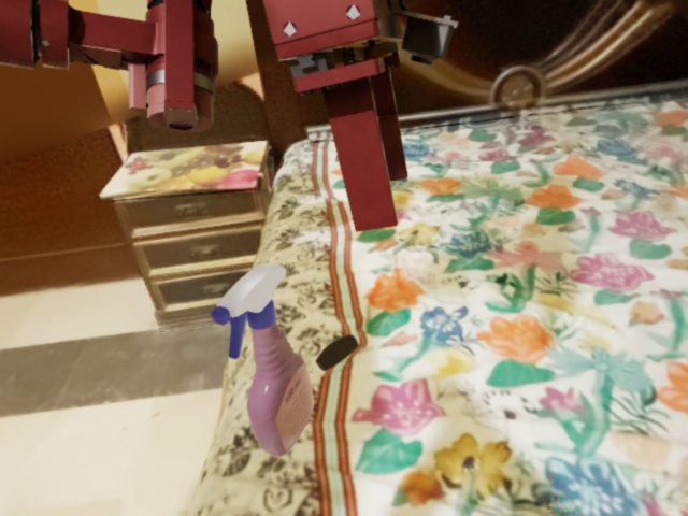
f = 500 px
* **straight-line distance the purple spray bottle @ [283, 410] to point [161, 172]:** 962 mm
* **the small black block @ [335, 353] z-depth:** 717 mm
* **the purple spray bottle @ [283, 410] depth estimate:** 571 mm
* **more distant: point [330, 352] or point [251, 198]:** point [251, 198]
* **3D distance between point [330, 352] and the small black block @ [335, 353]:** 8 mm
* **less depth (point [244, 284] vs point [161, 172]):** point [244, 284]
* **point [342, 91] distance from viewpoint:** 229 mm
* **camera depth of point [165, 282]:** 1450 mm
